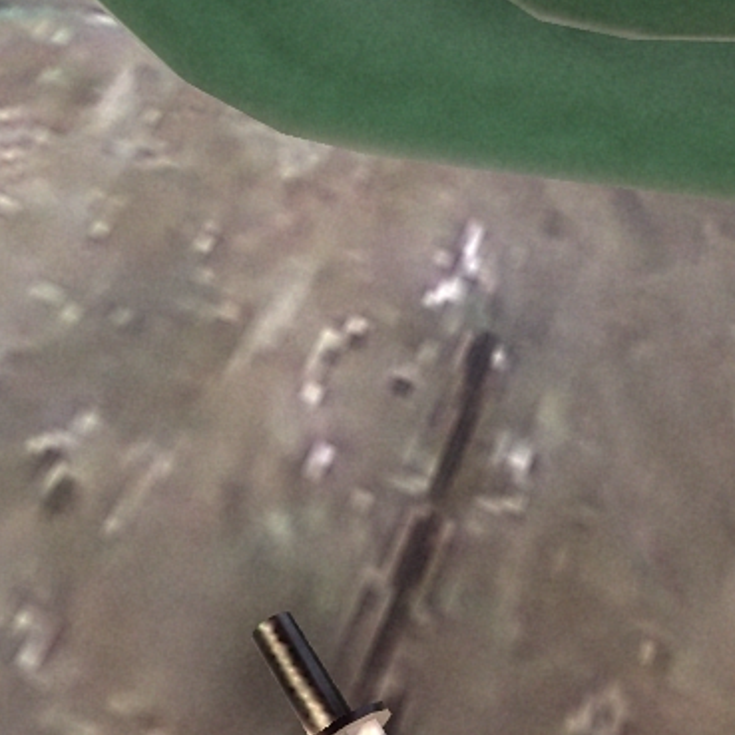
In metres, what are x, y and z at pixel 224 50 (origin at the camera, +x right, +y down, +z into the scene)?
(-0.013, -0.028, 0.078)

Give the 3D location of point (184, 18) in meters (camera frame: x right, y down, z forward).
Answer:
(-0.016, -0.030, 0.074)

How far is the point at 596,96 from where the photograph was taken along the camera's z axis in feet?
0.29

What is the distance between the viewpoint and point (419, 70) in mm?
83

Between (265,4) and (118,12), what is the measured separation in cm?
1.3

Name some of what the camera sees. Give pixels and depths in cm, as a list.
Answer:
- steel bolt (345, 732): 8.1 cm

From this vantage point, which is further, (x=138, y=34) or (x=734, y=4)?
(x=138, y=34)

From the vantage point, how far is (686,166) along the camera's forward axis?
0.10 meters

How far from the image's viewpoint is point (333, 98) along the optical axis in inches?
3.28

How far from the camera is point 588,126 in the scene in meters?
0.09

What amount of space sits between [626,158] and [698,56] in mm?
12

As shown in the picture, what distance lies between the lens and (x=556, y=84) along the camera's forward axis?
8.8 cm

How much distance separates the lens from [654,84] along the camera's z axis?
90 mm

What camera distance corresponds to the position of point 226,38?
0.08m
